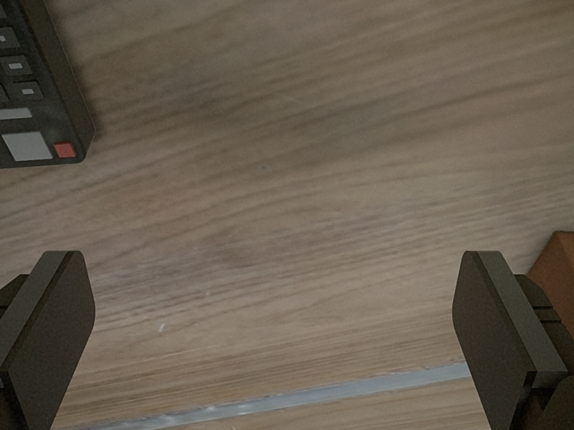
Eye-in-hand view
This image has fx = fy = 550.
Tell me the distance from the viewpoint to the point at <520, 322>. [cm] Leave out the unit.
10.0
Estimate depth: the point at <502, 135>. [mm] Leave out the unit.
217
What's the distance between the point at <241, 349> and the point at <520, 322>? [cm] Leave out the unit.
24.4
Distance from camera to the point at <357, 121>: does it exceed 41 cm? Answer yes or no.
no
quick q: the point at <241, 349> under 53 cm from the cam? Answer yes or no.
yes
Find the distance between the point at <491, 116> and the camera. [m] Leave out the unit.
0.211
